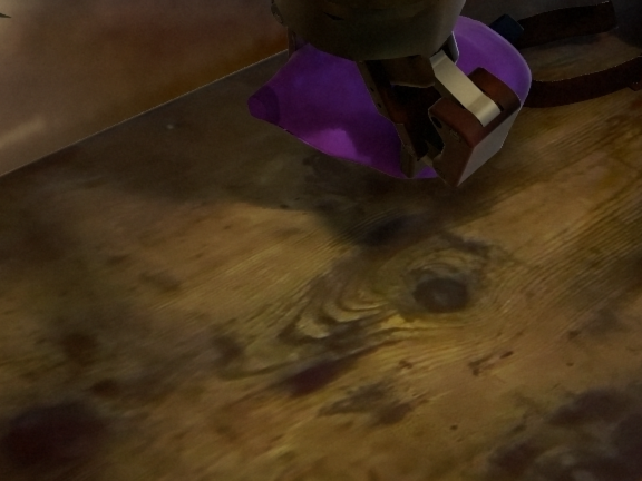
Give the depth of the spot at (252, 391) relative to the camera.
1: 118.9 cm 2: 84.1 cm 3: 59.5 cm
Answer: 3
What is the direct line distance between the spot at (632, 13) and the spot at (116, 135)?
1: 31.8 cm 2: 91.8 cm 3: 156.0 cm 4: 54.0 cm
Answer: 1
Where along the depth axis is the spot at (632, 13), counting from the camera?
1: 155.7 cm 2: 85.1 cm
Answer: 2
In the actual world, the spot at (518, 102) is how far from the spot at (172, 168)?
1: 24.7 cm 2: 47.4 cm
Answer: 1
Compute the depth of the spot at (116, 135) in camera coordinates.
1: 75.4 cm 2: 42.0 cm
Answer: 1
